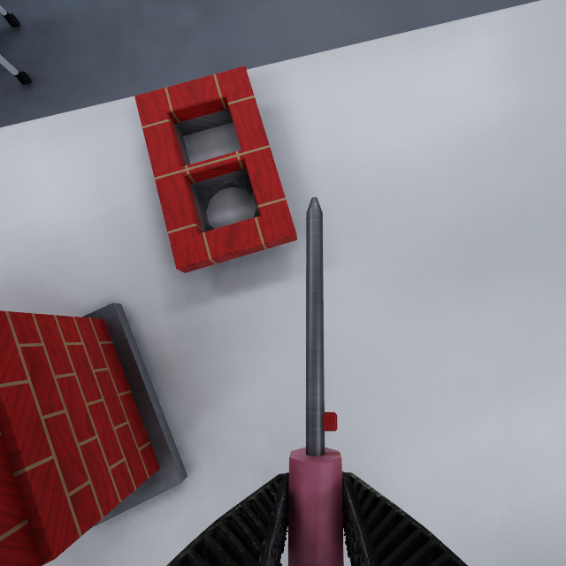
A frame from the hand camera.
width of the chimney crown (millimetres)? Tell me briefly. The estimated width of the chimney crown is 81 millimeters.
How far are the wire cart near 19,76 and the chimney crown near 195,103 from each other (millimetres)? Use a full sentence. The actual distance between the wire cart near 19,76 and the chimney crown near 195,103 is close to 1389 millimeters.
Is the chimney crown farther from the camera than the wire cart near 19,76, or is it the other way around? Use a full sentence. Between the chimney crown and the wire cart near 19,76, the more distant from the lens is the wire cart.
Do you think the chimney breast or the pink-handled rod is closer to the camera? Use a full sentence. Out of the chimney breast and the pink-handled rod, closest to the camera is the pink-handled rod.
